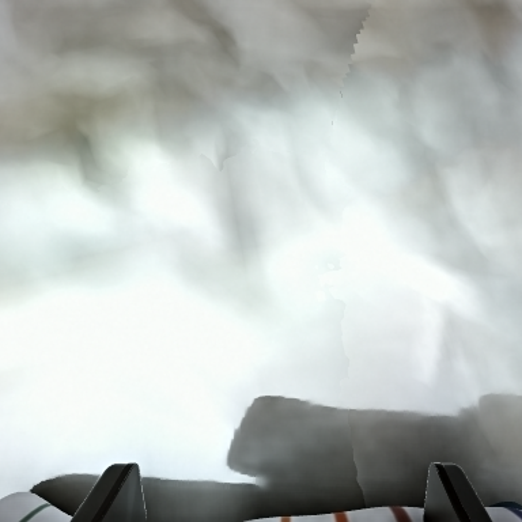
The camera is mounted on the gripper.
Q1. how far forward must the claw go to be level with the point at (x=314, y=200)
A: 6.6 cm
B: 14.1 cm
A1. A: 6.6 cm

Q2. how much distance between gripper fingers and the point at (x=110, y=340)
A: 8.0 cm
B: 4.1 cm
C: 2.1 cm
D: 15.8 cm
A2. A: 8.0 cm

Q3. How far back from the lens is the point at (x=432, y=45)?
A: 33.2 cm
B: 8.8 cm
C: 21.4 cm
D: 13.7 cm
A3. D: 13.7 cm

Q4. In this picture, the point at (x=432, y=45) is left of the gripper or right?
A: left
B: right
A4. B: right

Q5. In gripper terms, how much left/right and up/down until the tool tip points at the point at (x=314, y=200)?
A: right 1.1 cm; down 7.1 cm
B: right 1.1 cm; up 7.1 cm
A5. B: right 1.1 cm; up 7.1 cm

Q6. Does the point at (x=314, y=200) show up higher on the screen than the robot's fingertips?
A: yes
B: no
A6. A: yes

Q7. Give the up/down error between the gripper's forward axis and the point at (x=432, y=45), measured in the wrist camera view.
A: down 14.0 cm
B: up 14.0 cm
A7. B: up 14.0 cm

